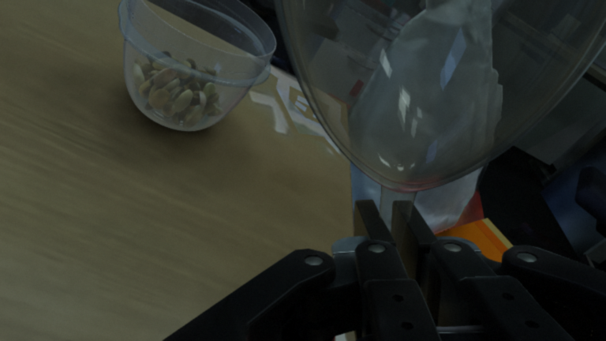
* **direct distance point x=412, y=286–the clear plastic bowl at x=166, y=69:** 0.189 metres
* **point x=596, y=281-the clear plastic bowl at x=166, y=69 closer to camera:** Point x=596, y=281
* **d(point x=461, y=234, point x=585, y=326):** 0.583 metres
